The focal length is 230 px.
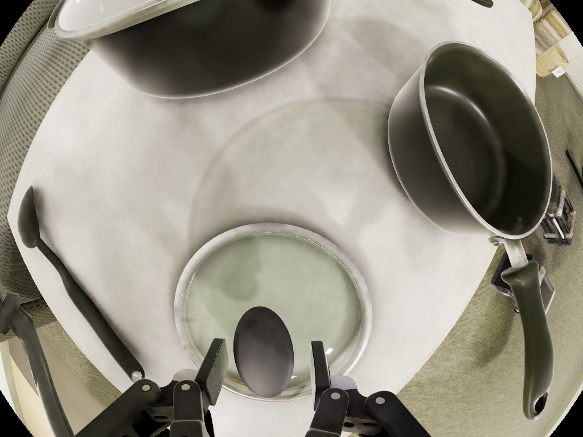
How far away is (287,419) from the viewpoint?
0.163m

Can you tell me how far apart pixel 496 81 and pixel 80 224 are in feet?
1.367

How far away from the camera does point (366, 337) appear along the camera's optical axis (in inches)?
6.06

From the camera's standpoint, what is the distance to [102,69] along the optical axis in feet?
0.573

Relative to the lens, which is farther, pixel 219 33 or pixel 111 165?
pixel 111 165

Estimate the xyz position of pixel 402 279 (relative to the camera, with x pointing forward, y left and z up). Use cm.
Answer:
(16.8, -8.9, -4.9)

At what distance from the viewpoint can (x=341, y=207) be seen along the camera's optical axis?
0.556 ft

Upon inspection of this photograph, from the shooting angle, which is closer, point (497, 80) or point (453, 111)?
point (497, 80)

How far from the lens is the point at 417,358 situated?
16.5cm

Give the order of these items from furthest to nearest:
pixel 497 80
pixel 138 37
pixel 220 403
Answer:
1. pixel 220 403
2. pixel 497 80
3. pixel 138 37

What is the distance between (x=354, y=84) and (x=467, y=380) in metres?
1.118

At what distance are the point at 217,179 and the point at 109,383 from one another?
1114mm

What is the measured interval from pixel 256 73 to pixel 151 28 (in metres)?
0.086

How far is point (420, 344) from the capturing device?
166mm

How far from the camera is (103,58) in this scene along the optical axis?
0.099m

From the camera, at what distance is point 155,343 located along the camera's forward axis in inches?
6.52

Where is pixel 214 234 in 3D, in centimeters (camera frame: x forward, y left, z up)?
(16.9, 5.8, -1.2)

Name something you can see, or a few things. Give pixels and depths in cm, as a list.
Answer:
- small black saucepan [475, 131]: 16.9 cm
- big black spoon [32, 227]: 14.3 cm
